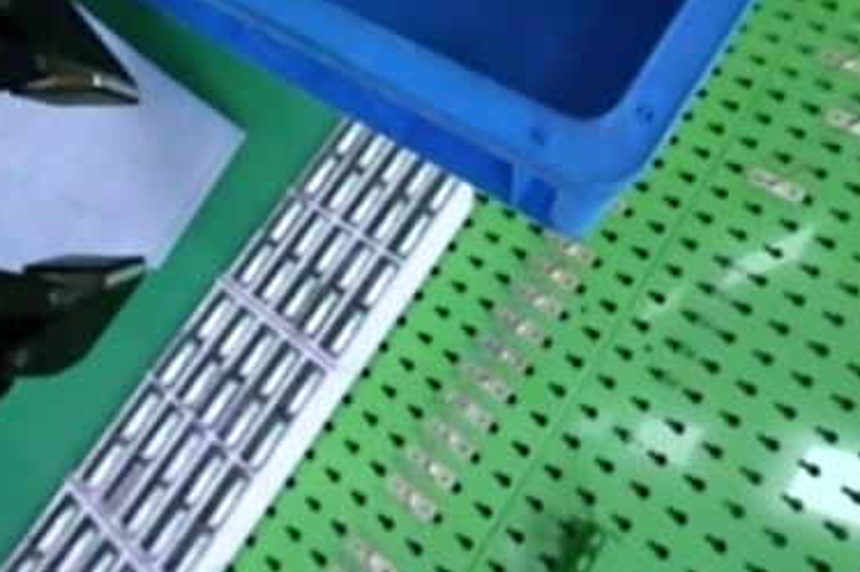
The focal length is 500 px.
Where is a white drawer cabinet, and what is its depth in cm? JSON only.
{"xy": [353, 289], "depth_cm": 68.5}
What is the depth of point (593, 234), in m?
0.794
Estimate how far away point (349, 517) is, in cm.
73.3
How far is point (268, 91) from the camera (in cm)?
60.2
